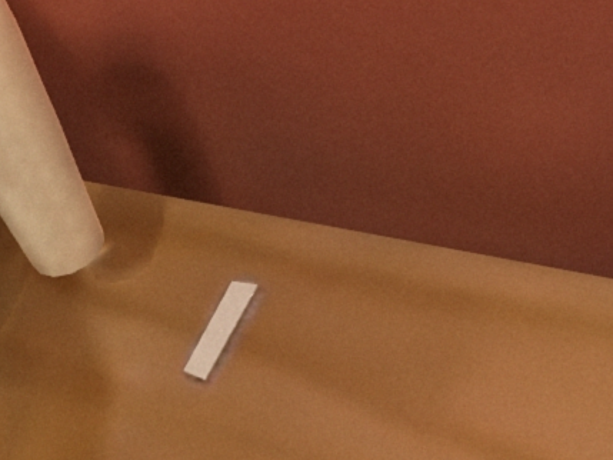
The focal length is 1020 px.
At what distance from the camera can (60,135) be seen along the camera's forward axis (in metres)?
0.289

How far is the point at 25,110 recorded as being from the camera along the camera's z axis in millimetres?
273

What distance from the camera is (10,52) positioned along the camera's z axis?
0.264 m

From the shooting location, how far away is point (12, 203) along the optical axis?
0.288 m

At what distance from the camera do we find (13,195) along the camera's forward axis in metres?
0.286
